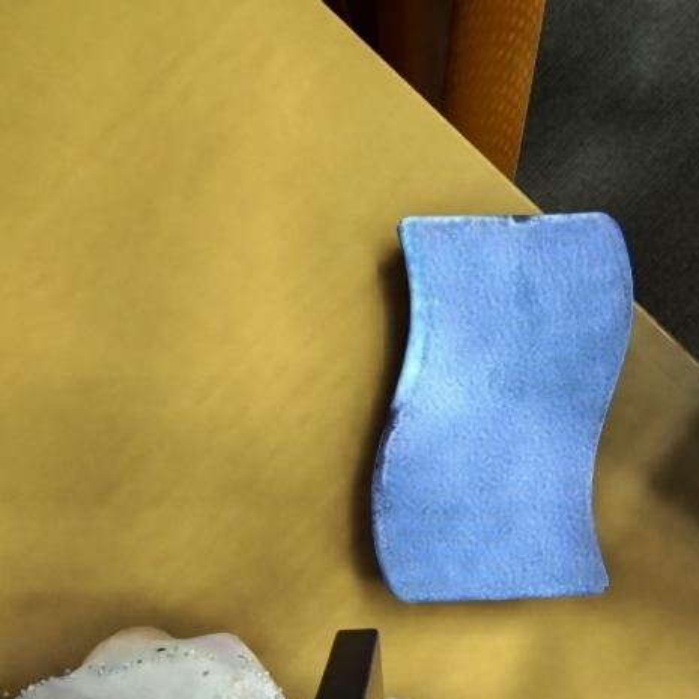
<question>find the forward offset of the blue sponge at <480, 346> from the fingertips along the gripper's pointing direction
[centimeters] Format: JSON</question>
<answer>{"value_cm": 9.7}</answer>
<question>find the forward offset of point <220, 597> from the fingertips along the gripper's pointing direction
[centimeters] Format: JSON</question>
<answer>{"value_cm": 9.8}</answer>
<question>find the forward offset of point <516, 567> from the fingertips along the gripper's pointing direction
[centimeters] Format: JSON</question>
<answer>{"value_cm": 8.2}</answer>
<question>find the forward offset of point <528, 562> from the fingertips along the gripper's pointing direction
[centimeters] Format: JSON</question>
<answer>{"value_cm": 8.2}</answer>
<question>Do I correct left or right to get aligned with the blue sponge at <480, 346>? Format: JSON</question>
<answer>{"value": "left"}</answer>
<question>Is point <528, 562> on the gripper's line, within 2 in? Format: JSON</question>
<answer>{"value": true}</answer>
